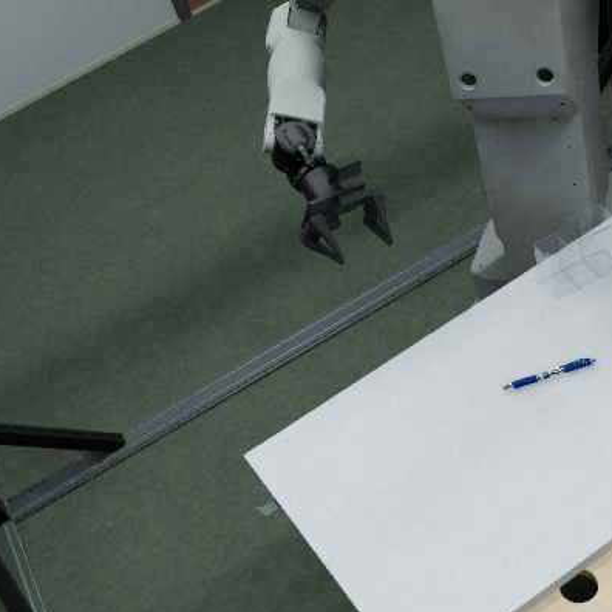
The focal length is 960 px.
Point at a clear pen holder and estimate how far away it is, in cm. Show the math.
Position in the image: (600, 255)
Opposite edges: (565, 222), (595, 282)
Span in pixels = sqrt((595 - 565)**2 + (282 - 222)**2) = 67 px
Actual span ~ 11.1 cm
Distance from the camera = focal length * actual span / span in pixels = 960 * 11.1 / 67 = 159.0 cm
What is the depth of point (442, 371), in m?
1.545
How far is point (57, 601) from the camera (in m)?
2.282
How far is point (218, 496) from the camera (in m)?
2.368
